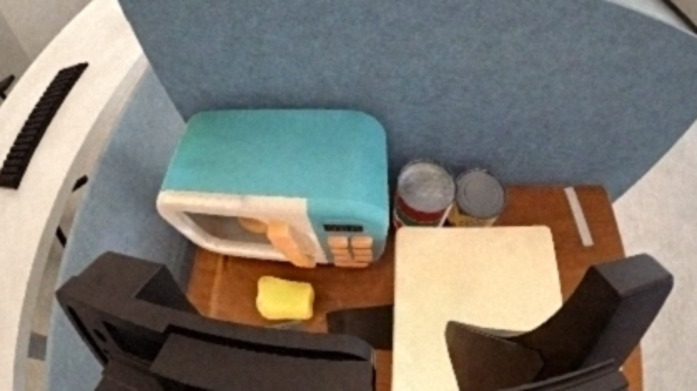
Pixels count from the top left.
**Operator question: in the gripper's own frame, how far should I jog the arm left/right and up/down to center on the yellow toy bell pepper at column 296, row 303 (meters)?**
You'd move 0.078 m left and 0.100 m down.

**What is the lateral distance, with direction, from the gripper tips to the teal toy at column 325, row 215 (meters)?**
0.037 m left.

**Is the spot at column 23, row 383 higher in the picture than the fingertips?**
No.

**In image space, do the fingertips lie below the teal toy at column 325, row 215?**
Yes.

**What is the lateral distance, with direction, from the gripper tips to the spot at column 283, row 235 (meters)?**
0.073 m left.

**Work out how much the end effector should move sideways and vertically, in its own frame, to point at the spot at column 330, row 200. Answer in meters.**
Move the gripper 0.033 m left and 0.026 m up.

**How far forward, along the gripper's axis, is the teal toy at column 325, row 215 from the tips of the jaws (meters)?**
0.093 m.

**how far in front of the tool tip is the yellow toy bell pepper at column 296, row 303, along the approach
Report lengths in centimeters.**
I'd say 11.3 cm.

